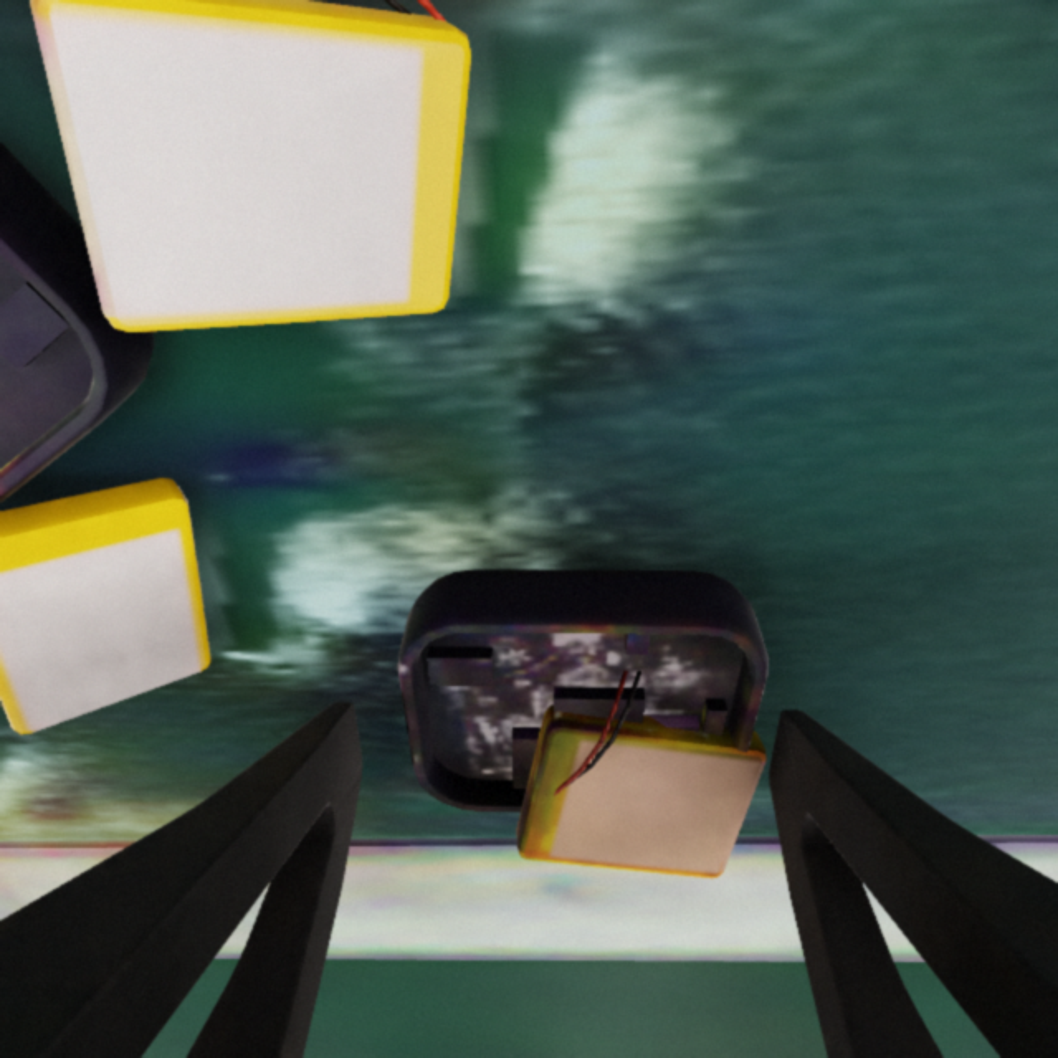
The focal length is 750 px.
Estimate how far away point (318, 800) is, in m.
0.10
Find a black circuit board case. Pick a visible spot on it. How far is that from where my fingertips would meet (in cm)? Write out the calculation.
Where the fingertips would meet: at (564, 736), depth: about 11.5 cm
Black circuit board case: at (599, 675), depth: about 10.8 cm
Forward = object depth - fingertip depth = 10.8 - 11.5 = -0.7 cm
Right of the fingertips: about 0.5 cm
Down from the fingertips: about -1.1 cm
Distance = sqrt(forward^2 + right^2 + down^2) = sqrt((-0.7)^2 + 0.5^2 + (-1.1)^2) = 1.4 cm
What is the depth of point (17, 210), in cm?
7.3
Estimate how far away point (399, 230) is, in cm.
7.4
